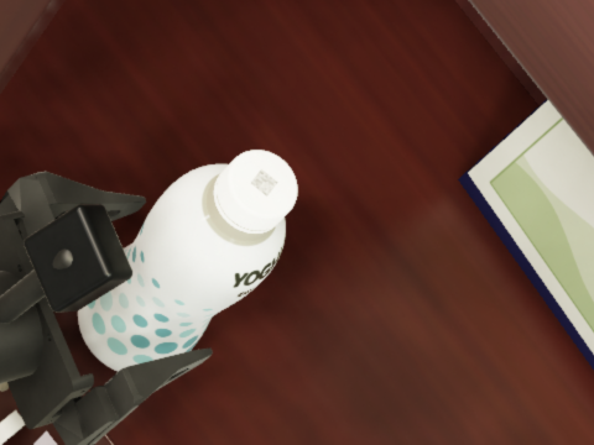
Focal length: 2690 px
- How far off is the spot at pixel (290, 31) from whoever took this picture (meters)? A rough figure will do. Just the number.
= 1.7
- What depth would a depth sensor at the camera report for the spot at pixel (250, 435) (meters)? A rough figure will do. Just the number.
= 1.5
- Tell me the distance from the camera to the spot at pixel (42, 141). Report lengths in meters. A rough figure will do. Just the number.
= 1.6
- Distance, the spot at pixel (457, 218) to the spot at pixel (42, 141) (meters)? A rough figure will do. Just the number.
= 0.3
